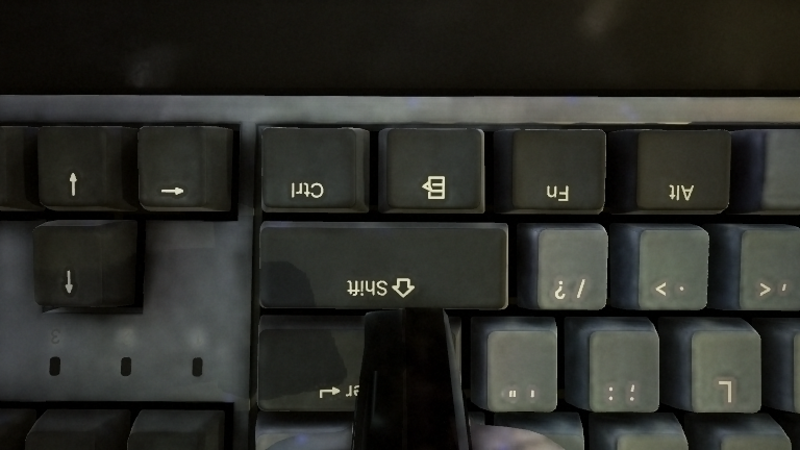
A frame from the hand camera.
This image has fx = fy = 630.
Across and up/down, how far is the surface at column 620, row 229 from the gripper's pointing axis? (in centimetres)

4.2 centimetres right, 1.1 centimetres up

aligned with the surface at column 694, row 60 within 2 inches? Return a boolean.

False

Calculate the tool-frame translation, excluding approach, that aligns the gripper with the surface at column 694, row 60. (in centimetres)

6.8 centimetres right, 4.0 centimetres up

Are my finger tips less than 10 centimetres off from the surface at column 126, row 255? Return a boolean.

True

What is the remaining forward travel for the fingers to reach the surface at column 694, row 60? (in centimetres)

Roughly 6.5 centimetres

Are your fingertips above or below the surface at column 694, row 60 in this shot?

Below

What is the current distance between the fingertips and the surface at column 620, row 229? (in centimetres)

Roughly 5.3 centimetres

